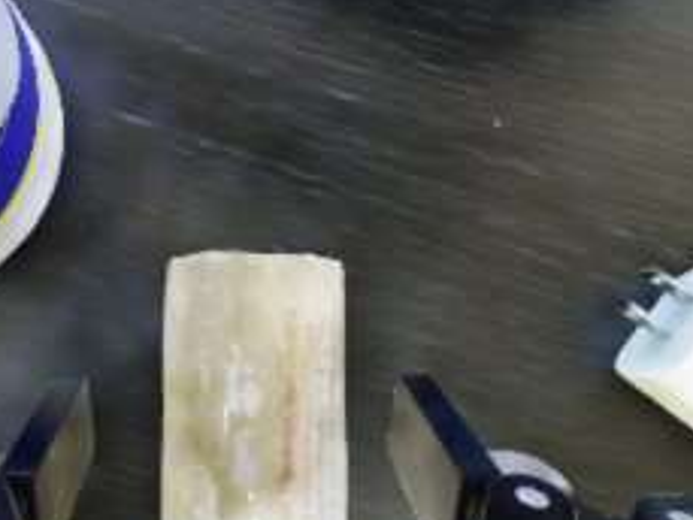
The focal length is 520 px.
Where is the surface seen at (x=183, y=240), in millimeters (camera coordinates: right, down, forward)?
(-56, -6, 163)

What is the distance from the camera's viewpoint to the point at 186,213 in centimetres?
16.5

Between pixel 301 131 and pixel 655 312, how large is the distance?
0.413 ft

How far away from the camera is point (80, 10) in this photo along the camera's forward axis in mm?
167

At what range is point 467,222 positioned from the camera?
7.36 inches

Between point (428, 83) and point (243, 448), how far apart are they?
13.5cm

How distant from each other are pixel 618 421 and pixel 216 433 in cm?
13.6

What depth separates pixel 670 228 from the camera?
20.3cm

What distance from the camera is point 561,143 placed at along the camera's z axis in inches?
7.82

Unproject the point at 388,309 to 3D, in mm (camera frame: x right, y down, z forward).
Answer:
(9, 18, 176)

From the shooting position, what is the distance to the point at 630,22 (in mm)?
211

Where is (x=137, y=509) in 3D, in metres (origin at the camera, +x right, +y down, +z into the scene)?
(-0.067, 0.079, 0.146)

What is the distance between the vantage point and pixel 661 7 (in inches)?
8.45

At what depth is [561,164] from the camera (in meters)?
0.198

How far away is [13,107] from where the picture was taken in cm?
11.8
